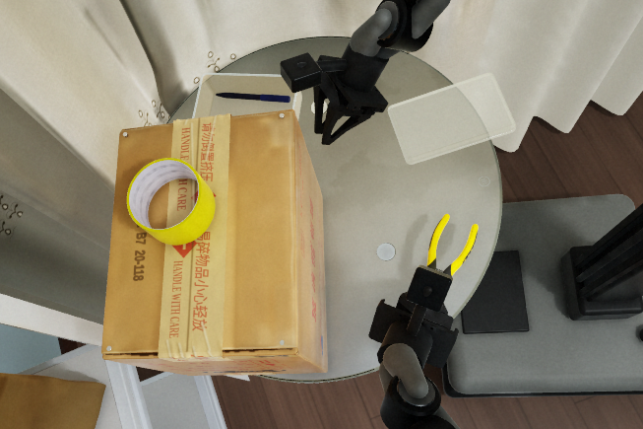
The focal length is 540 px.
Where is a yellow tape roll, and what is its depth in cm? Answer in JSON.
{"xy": [164, 171], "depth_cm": 60.5}
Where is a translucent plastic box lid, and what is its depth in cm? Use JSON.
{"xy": [483, 104], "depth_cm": 85.0}
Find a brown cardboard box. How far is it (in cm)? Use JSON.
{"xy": [208, 293], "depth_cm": 58.2}
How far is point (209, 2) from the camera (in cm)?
83.5
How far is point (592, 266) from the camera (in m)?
1.10
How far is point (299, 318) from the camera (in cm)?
57.8
